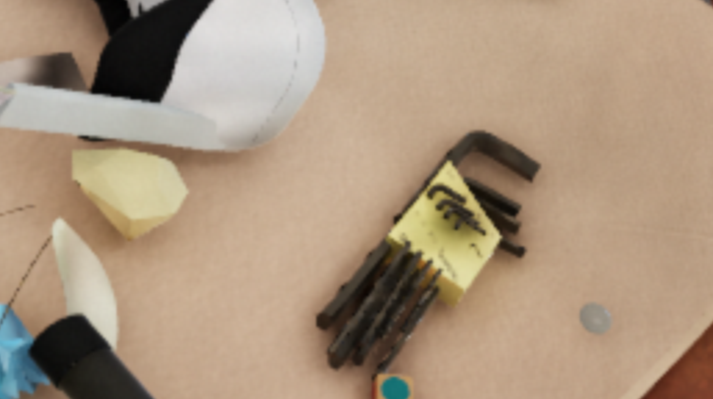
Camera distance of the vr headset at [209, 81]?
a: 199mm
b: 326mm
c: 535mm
c
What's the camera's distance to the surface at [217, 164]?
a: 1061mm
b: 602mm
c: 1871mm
b
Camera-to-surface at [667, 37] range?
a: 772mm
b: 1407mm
a
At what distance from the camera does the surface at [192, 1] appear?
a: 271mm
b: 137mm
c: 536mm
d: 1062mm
c
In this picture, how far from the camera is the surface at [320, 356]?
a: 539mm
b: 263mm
a
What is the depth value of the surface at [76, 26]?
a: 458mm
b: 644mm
b
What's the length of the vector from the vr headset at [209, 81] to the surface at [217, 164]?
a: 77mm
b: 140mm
a
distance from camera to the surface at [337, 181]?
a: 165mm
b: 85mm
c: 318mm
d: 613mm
d
